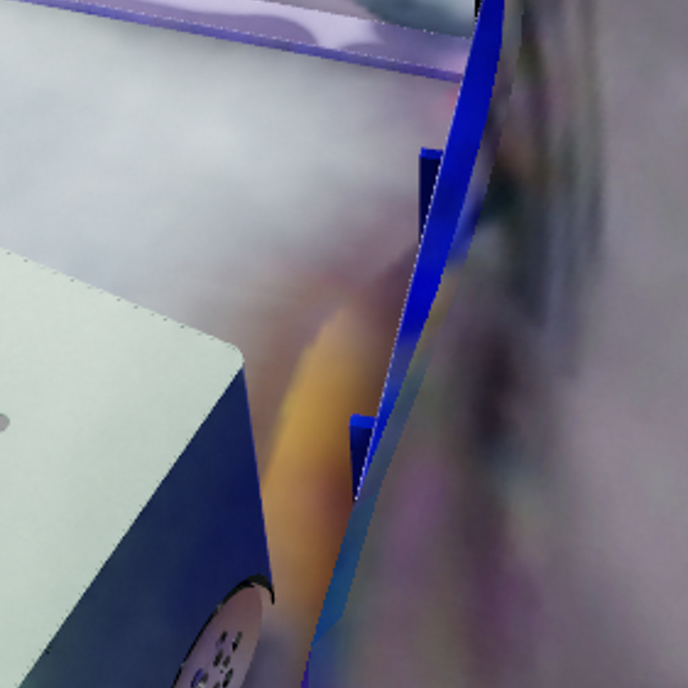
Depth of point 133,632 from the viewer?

Its depth is about 1001 mm.

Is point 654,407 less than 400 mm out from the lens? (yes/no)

No

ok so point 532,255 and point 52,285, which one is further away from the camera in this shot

Farther: point 52,285

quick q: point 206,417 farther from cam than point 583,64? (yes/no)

Yes

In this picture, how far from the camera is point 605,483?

Maybe 708 mm.

